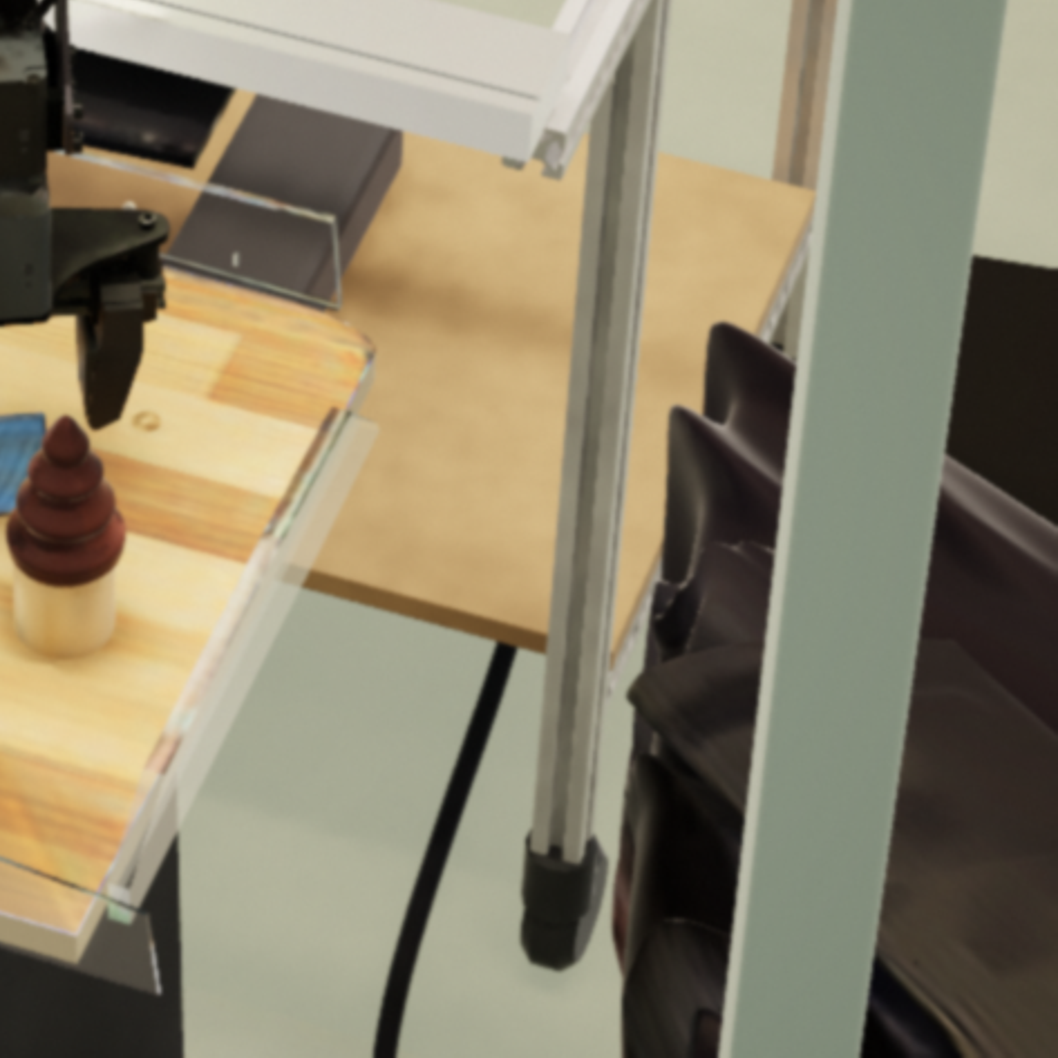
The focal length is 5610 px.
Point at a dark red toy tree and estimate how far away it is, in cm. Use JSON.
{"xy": [61, 544], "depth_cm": 154.2}
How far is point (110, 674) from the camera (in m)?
1.570
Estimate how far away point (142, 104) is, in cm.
177.3
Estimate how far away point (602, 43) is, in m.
1.781
